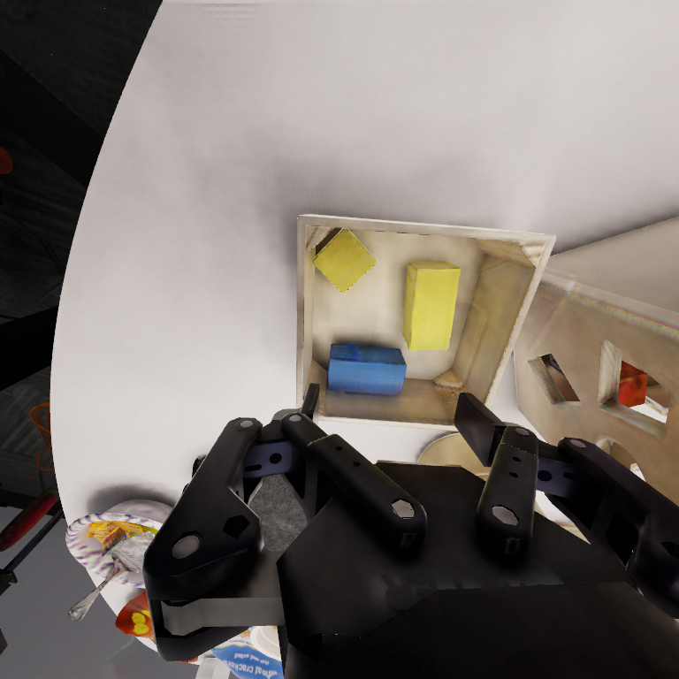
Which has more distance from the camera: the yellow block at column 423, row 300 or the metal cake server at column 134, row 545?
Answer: The metal cake server
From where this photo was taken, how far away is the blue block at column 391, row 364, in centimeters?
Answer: 20.3 centimeters
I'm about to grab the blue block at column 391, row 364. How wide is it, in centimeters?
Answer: 3.8 centimeters
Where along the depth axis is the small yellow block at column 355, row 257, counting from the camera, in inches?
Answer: 6.7 inches
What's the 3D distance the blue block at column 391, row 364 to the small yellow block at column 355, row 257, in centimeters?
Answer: 8.3 centimeters
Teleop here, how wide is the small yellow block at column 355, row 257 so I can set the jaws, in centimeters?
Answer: 3.0 centimeters
